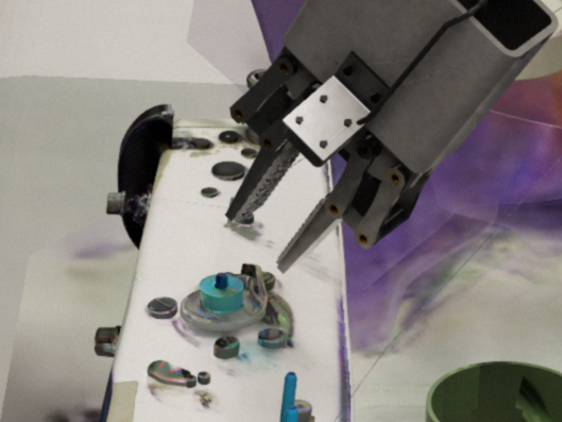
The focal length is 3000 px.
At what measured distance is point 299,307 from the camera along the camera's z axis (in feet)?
5.093

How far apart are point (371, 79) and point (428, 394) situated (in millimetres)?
282

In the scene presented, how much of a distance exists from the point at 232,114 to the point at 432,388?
239mm

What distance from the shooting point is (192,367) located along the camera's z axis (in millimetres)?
1498

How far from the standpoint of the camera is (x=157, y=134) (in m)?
1.688

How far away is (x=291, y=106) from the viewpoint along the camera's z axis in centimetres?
143.4

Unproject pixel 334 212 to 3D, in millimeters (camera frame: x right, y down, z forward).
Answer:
(26, 1, 1448)

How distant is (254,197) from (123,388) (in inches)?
4.50

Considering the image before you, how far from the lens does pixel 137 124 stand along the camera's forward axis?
1.686 meters

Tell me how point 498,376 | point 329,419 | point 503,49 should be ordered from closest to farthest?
point 503,49 → point 329,419 → point 498,376

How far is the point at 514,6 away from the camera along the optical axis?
135.6cm

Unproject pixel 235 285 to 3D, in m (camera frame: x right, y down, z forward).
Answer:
(-0.023, 0.038, 1.528)

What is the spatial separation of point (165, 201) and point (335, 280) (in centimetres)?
11.7

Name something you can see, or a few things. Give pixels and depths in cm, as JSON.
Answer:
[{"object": "teal cylinder", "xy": [235, 296], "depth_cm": 152.1}]

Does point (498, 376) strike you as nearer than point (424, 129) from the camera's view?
No

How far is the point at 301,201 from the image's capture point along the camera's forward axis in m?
1.646

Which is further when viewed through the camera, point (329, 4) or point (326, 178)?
point (326, 178)

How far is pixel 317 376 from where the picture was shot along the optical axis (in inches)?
58.98
